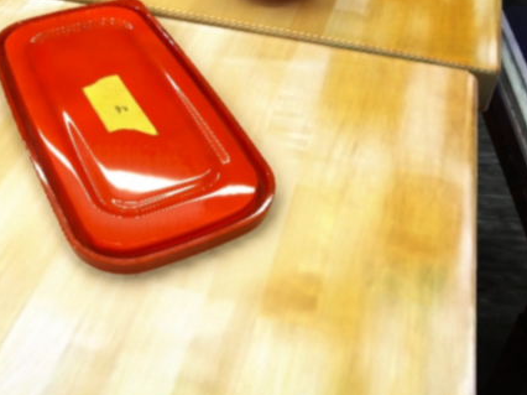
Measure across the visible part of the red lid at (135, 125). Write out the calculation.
True size: about 12.1 cm
Endpoints: (35, 170), (215, 90)
Size in the image = sqrt((215 - 35)^2 + (170 - 90)^2) = 197 px
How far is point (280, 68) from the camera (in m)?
0.475
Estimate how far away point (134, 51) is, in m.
0.462
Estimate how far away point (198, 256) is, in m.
0.349
